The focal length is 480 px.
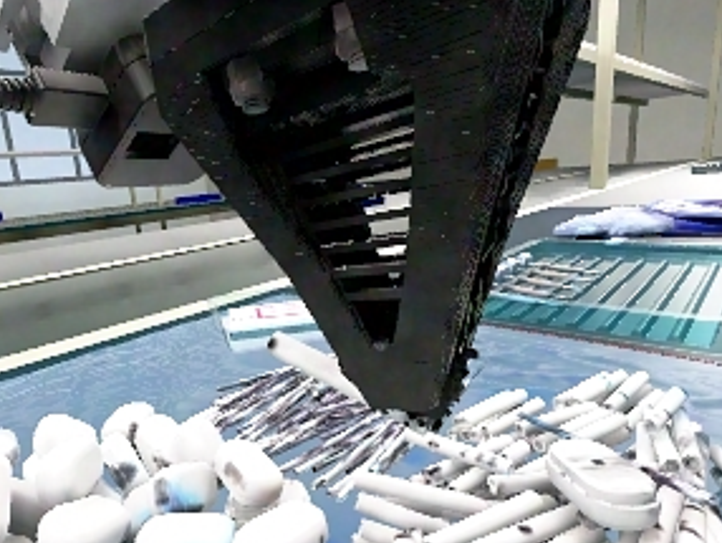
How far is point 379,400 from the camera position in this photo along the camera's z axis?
9.7 cm

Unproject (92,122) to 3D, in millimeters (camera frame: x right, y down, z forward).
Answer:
(-75, -41, 119)

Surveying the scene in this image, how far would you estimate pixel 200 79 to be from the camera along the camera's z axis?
80 mm

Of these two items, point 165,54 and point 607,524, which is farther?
point 607,524

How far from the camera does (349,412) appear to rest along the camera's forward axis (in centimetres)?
24.9

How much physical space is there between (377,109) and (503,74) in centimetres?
3.6

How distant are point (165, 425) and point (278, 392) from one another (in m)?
0.089

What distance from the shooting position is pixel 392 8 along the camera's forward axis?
0.208 ft

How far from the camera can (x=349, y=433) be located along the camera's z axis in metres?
0.234

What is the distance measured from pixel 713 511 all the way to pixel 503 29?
0.198 m

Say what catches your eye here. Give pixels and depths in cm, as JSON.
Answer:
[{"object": "white sleeve", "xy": [321, 372], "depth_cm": 10.7}]

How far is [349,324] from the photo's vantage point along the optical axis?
9.3 centimetres

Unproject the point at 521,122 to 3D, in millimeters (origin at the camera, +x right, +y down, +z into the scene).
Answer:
(22, -22, 77)

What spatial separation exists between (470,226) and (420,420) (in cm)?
4.2

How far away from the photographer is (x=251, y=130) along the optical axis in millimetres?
88

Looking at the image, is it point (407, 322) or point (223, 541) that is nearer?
point (407, 322)

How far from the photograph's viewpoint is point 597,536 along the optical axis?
15.2cm
